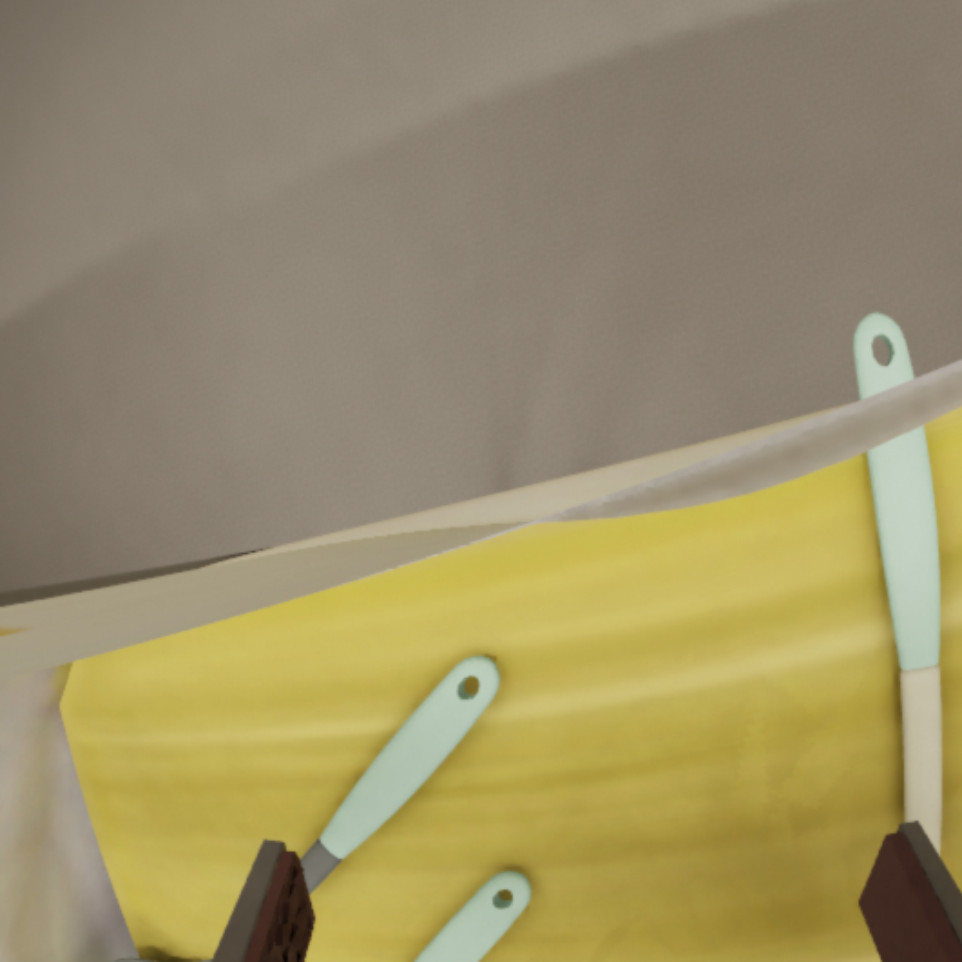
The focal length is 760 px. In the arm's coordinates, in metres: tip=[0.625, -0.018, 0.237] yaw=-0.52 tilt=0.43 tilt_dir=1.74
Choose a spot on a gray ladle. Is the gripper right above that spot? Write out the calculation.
Gray ladle: at (435, 743)
Where the gripper would land: (684, 670)
Offset right in the image ≈ -0.086 m
Offset up in the image ≈ -0.032 m
Image right, in the arm's axes = (cos(yaw), sin(yaw)) = (cos(-0.52), sin(-0.52)) = (0.868, -0.497)
Image up, in the arm's axes = (-sin(yaw), cos(yaw)) = (0.497, 0.868)
Move = offset right × image right + offset up × image up = -0.086 × (0.868, -0.497) + (-0.032) × (0.497, 0.868) = (-0.091, 0.015) m
New position = tip + move = (0.625, -0.018) + (-0.091, 0.015) = (0.534, -0.003) m
Length of the move = √((-0.091)² + 0.015²) = 0.092 m
Lined up (within 0.02 m)? 0.092 ≥ 0.02, so no
